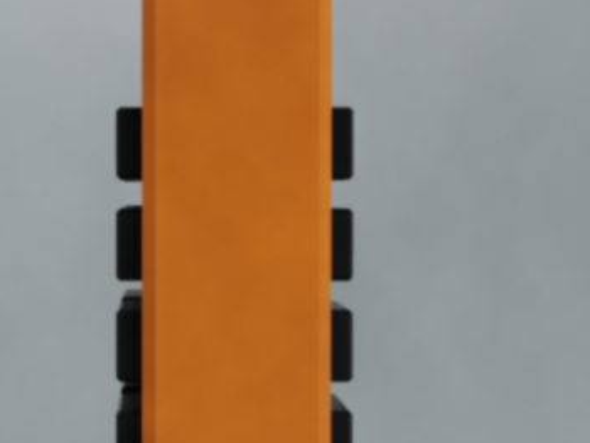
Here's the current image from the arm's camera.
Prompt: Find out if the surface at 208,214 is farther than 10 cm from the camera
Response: no

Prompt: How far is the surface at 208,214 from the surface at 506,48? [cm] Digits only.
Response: 20.6

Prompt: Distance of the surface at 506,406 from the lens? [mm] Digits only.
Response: 278

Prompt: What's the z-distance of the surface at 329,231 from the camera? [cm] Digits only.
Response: 8.7

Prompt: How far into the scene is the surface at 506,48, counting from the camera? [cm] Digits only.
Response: 27.9

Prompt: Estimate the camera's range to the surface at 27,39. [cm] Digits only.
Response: 26.5

